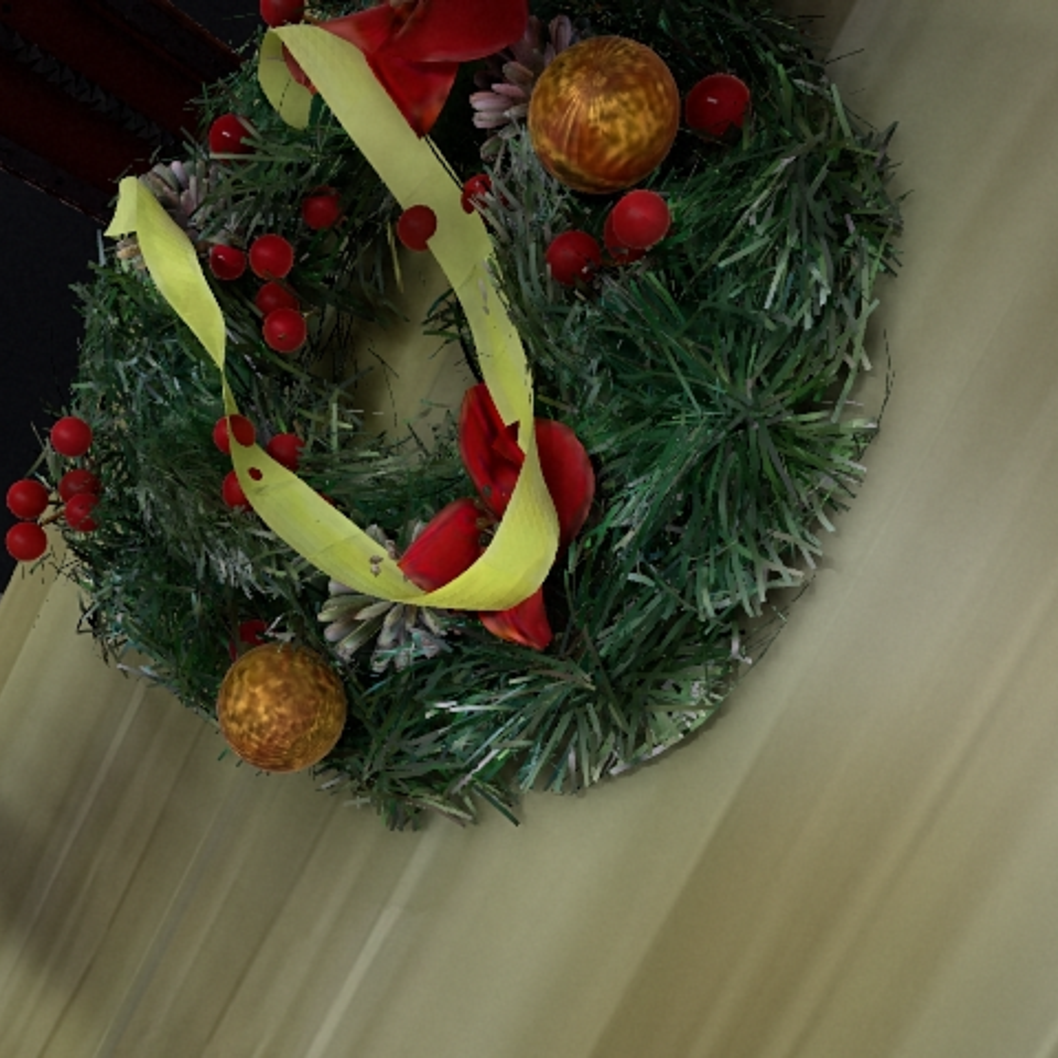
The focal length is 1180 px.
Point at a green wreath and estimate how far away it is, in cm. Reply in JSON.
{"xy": [611, 455], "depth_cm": 32.7}
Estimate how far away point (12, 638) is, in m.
0.534
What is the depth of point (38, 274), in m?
1.486
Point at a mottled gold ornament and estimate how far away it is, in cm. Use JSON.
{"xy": [585, 137], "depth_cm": 30.4}
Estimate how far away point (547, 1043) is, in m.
0.347
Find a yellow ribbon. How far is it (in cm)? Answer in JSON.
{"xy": [355, 109], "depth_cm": 37.2}
